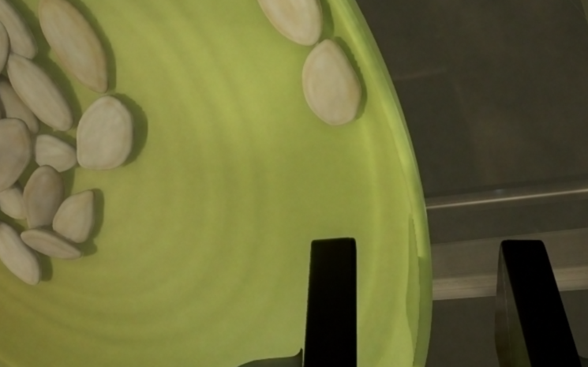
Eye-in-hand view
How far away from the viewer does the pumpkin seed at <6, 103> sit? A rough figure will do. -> ~21 cm.
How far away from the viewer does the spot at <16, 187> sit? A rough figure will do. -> ~22 cm.
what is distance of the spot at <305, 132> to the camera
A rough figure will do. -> ~18 cm.
